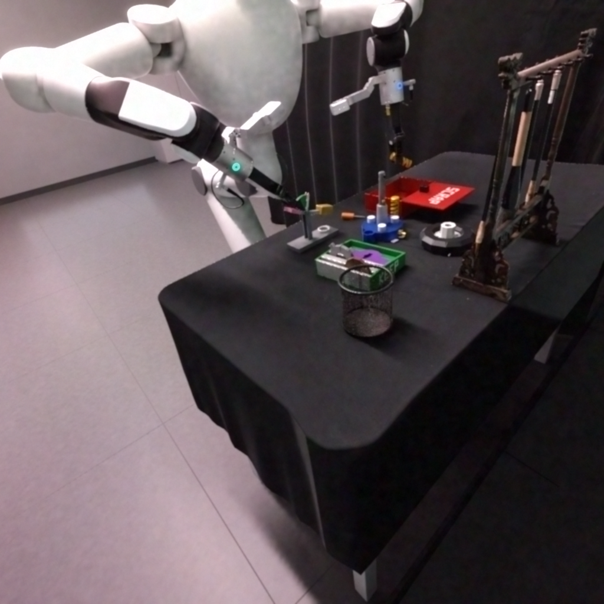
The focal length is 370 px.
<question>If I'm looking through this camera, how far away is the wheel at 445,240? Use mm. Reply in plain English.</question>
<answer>797 mm or so.</answer>
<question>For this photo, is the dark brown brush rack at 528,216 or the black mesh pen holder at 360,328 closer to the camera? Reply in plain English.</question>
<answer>That would be the black mesh pen holder.</answer>
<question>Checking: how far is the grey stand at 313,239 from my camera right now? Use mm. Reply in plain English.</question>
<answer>The depth is 922 mm.</answer>
